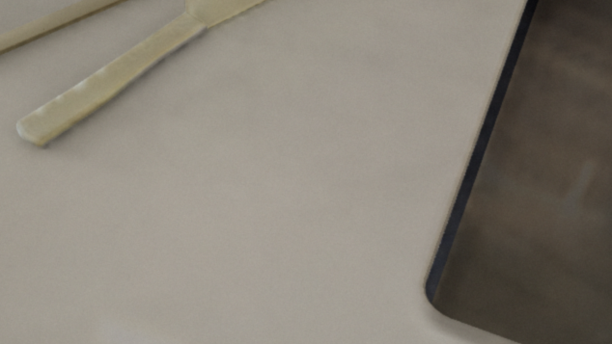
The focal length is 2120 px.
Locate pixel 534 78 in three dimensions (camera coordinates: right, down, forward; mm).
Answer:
(104, -43, 966)

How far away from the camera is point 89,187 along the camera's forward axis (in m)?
0.66

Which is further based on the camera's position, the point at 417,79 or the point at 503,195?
the point at 503,195

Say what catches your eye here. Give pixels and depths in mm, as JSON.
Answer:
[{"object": "chopstick", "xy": [73, 12], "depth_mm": 709}, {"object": "beige knife", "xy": [163, 41], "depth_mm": 705}]

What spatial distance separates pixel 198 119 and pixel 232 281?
2.66 inches

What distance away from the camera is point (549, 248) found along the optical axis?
0.90m

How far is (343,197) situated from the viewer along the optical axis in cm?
67.9

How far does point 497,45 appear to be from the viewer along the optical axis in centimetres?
74.1

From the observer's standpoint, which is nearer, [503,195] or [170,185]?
[170,185]

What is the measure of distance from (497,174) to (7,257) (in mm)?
333

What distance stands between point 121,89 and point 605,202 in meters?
0.31

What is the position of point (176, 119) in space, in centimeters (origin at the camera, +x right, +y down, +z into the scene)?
(-4.2, -1.7, 68.9)

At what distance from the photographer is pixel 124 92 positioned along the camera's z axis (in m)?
0.69

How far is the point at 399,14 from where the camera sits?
29.21 inches

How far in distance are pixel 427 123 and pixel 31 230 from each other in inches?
5.64

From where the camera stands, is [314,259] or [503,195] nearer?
[314,259]

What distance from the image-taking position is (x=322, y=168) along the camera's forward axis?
686mm

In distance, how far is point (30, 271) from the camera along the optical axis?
25.01 inches
